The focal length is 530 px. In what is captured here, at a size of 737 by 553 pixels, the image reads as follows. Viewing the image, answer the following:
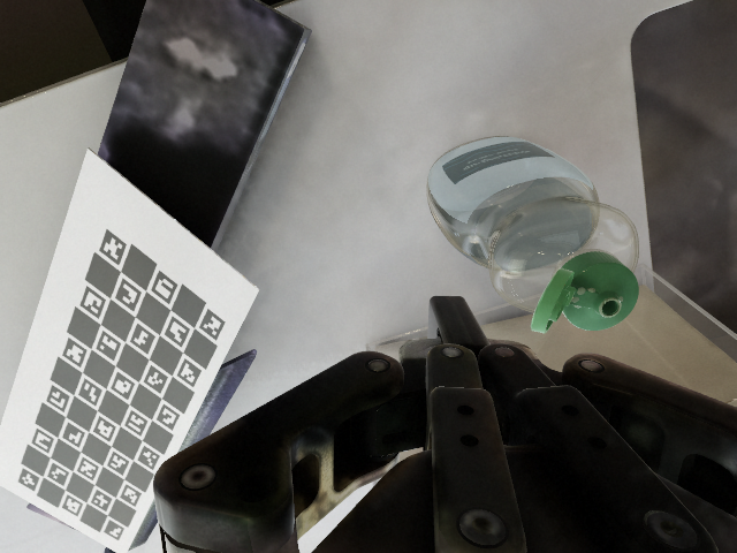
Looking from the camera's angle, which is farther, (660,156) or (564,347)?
(660,156)

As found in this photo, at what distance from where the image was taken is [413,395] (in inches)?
4.67

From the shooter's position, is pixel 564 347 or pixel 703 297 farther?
pixel 703 297

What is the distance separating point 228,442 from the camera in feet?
0.302

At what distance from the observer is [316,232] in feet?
1.372

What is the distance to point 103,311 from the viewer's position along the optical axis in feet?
1.151

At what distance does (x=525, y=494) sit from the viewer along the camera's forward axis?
8.5cm

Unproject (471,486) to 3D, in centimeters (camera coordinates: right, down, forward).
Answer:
(1.5, 3.1, 7.7)

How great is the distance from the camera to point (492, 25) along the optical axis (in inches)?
14.22

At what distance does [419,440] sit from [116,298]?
28.6 centimetres

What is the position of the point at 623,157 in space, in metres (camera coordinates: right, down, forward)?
(0.193, -0.090, 0.401)

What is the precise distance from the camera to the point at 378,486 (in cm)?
8.8

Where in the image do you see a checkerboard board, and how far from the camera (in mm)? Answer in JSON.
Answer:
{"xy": [143, 381], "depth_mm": 374}

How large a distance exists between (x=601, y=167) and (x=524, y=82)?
0.090m

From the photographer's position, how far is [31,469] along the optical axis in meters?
0.408

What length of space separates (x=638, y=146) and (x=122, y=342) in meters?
0.398

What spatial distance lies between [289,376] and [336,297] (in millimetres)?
89

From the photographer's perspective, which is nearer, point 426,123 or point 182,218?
point 182,218

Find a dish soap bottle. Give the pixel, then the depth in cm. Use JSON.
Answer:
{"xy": [517, 192], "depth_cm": 26.7}
